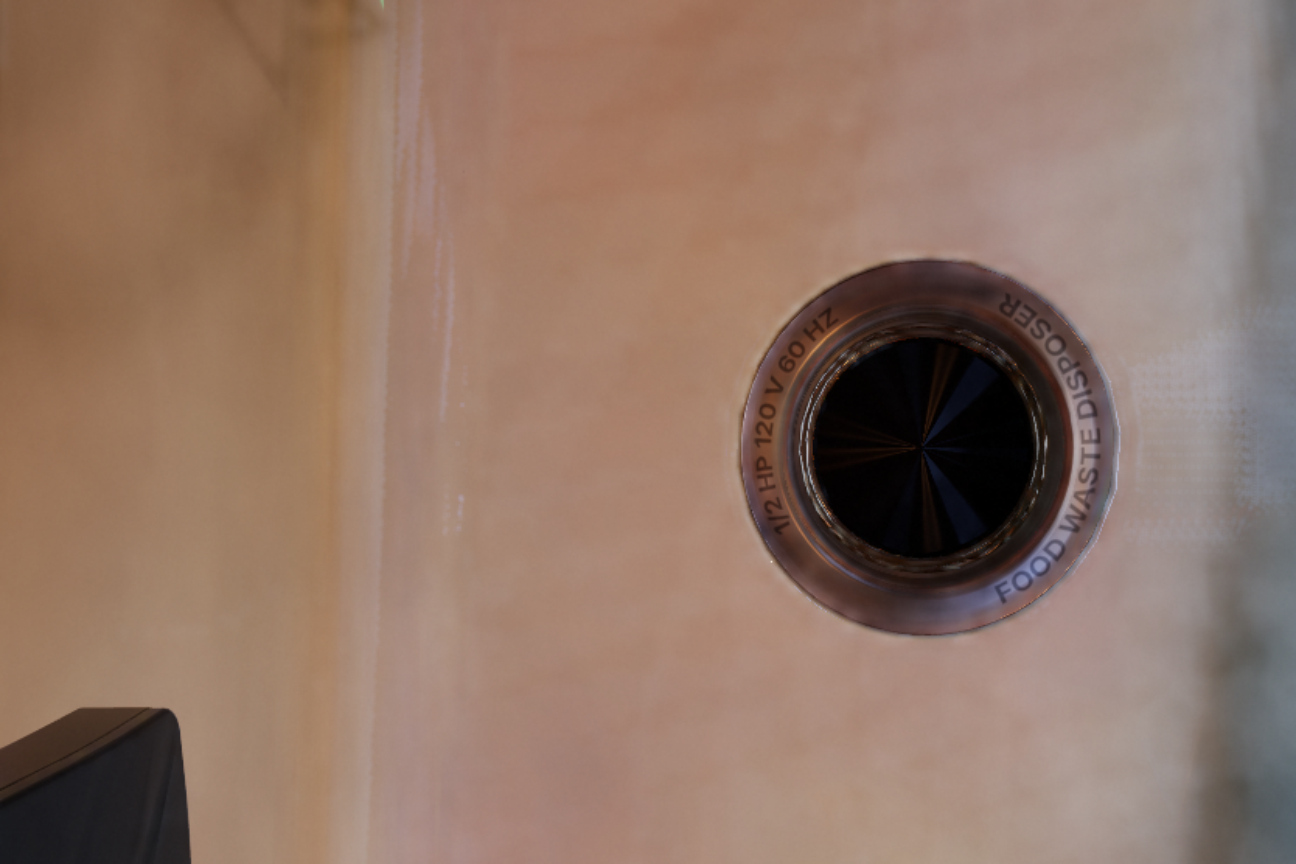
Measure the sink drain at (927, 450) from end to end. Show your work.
Physical size: about 11.4 cm
Edges: (927, 261), (927, 635)
Size in the image = 635 - 261 = 374 px
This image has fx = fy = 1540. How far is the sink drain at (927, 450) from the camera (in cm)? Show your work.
Depth = focal length * physical size / size in the image = 1540 * 11.4 / 374 = 46.9 cm
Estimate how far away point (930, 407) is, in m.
0.52
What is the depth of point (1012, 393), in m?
0.52
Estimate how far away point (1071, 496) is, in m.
0.47
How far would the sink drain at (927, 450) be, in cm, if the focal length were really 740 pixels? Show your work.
Depth = focal length * physical size / size in the image = 740 * 11.4 / 374 = 22.6 cm
